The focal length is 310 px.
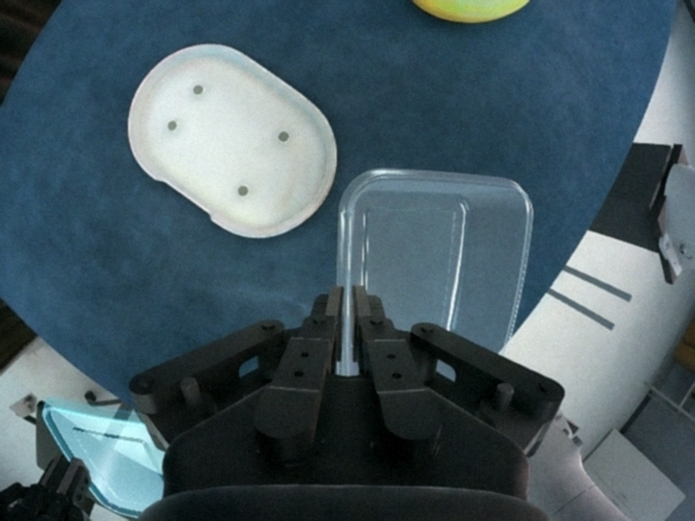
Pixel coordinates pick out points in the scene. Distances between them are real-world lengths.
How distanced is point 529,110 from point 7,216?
0.524 metres

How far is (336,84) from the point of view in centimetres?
21.0

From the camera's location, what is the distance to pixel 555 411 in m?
0.067

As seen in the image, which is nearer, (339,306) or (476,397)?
(476,397)

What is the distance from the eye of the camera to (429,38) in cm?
20.9

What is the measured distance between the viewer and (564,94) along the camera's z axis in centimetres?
24.2

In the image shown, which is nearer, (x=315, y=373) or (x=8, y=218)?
(x=315, y=373)

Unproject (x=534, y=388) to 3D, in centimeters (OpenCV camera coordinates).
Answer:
(5.3, 3.6, 7.2)

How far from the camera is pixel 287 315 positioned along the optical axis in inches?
10.05

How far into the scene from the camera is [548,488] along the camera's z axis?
10.25 inches

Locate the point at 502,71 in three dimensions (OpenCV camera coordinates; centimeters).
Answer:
(14.2, -17.3, 22.6)

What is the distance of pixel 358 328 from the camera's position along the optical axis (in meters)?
0.119

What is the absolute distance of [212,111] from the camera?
19.7 centimetres

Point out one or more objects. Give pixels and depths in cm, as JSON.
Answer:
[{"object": "white oval tray", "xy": [277, 177], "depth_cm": 22.1}]

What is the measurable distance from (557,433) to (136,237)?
0.547 m

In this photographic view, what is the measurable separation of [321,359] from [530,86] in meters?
0.309

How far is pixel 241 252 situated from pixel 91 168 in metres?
0.151

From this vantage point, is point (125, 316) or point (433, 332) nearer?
point (433, 332)
